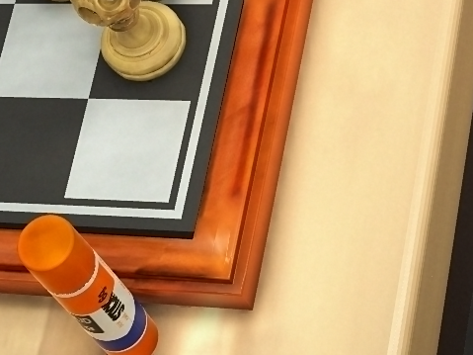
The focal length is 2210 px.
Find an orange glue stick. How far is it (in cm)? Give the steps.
Location: (111, 330)
Edges: (87, 332), (131, 292)
Size in pixels = sqrt((131 - 87)^2 + (332 - 292)^2) = 59 px
Real size: about 2.0 cm
Distance from the camera = focal length * real size / size in pixels = 2210 * 2.0 / 59 = 74.9 cm
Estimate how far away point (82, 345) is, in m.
0.769
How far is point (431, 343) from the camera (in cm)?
75.4
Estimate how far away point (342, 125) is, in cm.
77.9
